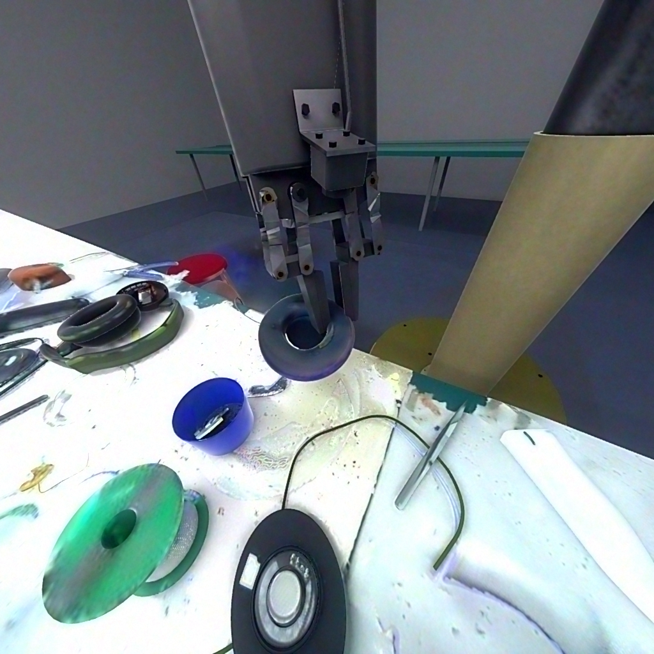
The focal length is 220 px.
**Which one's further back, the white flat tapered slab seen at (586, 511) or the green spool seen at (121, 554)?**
white flat tapered slab

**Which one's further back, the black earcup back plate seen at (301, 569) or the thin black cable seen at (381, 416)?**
thin black cable

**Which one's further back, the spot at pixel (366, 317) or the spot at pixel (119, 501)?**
spot at pixel (366, 317)

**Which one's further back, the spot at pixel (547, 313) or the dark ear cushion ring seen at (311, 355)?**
spot at pixel (547, 313)

